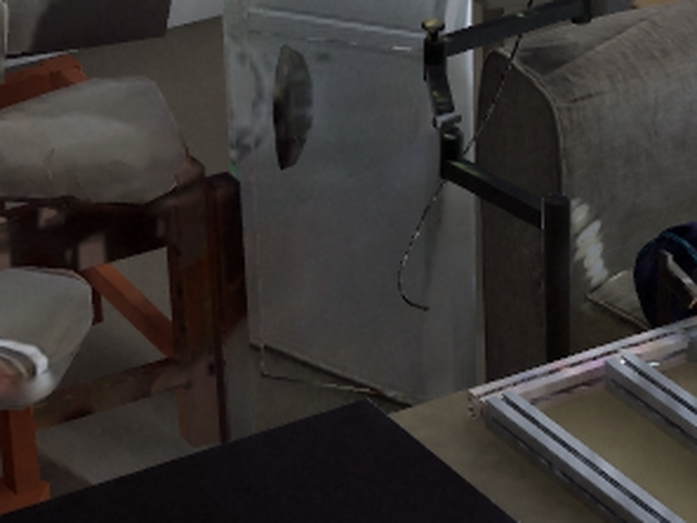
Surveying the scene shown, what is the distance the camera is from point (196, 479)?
122.09 inches

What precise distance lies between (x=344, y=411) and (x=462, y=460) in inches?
6.30

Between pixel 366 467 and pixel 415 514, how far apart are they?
0.345 feet

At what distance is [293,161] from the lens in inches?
176.86

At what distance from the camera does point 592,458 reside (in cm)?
321.6

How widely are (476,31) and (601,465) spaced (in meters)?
0.803

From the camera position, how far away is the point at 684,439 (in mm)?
3296

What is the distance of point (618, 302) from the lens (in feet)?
13.934

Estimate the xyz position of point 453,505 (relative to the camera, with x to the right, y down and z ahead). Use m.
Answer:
(0.105, 0.245, 3.043)

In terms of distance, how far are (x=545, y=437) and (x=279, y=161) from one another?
132.6cm

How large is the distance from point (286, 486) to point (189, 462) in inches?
4.45

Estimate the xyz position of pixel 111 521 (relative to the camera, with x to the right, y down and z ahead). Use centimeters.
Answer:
(-23.7, 26.1, 303.4)

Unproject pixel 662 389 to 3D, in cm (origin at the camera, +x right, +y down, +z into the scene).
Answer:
(34.9, 14.2, 335.9)

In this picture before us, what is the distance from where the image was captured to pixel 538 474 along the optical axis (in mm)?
3262

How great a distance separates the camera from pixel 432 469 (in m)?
3.104

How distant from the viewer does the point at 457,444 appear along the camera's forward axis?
3.324 metres

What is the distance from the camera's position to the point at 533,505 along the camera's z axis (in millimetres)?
3208
